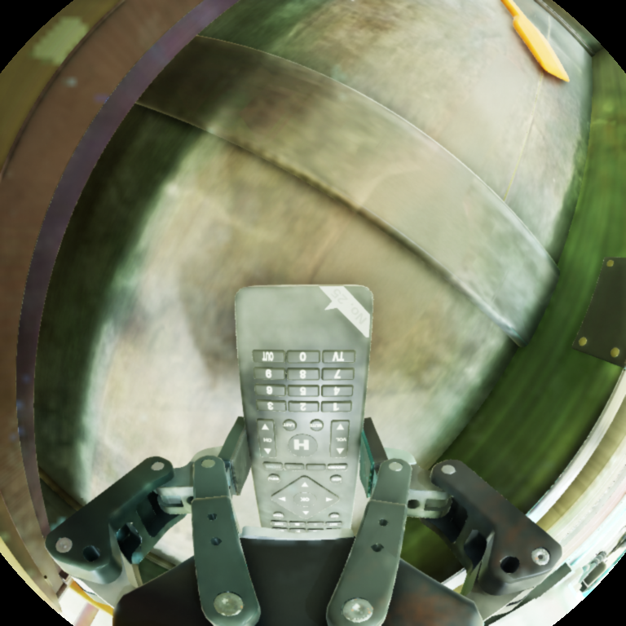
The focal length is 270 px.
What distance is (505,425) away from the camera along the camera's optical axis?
5.08 inches

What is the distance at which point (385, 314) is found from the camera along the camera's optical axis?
0.482 feet

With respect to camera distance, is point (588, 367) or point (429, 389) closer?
point (588, 367)

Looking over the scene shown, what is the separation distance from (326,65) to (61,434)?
0.368 meters

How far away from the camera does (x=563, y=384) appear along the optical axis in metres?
0.103

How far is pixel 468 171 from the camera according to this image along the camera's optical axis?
128 mm

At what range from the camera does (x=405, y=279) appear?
0.144m

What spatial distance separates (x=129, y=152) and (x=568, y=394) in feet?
0.987

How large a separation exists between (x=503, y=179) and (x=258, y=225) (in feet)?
0.530

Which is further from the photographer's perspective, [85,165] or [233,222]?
[233,222]

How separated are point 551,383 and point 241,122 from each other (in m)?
0.231

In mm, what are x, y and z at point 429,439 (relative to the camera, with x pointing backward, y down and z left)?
(-162, 87, -81)

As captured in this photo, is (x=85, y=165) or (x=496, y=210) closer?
(x=85, y=165)

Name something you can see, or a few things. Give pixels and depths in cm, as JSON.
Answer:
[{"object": "remote control", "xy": [315, 369], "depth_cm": 10.6}]

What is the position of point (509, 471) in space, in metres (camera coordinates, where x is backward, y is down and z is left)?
(-0.106, 0.089, -0.110)

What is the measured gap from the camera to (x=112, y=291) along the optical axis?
0.141 meters

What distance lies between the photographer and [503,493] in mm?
100

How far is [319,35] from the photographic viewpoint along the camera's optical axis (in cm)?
11.6
